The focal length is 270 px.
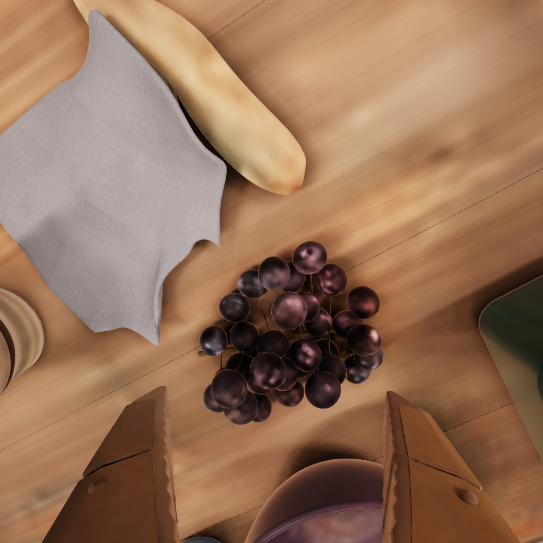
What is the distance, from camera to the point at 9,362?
0.521 ft

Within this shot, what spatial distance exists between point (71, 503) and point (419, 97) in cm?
22.5

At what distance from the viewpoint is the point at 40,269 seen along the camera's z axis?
0.178 m

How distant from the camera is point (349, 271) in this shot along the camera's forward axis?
181mm

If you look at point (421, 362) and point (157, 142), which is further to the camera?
point (421, 362)

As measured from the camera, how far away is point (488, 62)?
0.152 metres

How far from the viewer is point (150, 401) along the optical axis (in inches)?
4.56

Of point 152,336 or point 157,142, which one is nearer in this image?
point 157,142

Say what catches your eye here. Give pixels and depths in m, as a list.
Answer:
- grey cloth [133,186]: 0.152 m
- dark red grapes [292,312]: 0.134 m

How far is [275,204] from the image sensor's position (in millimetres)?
171

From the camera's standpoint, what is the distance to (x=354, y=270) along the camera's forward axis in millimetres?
180

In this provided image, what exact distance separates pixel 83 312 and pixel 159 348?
55mm

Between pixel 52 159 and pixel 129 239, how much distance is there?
0.192 ft

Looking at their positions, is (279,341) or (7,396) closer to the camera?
(279,341)

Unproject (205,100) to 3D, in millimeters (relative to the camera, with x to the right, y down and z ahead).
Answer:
(-33, -84, 136)

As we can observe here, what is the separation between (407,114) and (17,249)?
10.10 inches

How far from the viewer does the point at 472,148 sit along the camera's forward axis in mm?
162

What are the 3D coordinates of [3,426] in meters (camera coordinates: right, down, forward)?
(-0.207, 0.120, 0.212)
